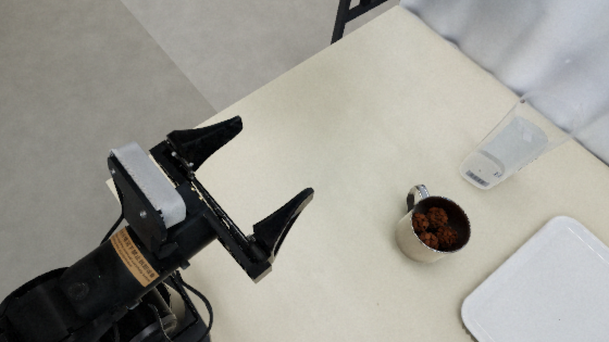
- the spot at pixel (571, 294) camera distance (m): 0.59
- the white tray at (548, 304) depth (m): 0.58
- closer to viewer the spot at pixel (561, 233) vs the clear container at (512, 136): clear container at (512, 136)
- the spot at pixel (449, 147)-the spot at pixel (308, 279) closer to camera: spot at pixel (308, 279)
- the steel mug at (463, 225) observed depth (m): 0.56
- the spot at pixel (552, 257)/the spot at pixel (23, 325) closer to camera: spot at pixel (23, 325)
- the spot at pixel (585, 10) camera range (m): 0.60
